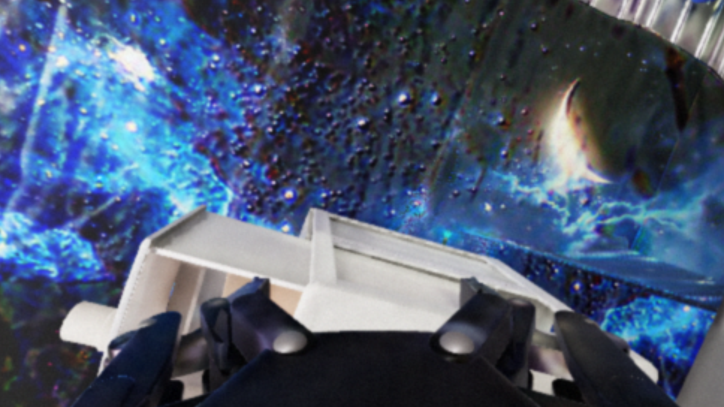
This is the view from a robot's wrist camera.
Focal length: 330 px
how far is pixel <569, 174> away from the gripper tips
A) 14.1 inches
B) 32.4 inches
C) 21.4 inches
A
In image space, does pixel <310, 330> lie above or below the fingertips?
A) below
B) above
A
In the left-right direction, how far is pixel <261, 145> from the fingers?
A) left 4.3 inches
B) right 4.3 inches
A
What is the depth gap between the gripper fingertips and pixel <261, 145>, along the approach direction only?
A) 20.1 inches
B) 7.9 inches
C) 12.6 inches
B
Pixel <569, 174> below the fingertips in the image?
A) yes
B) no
B
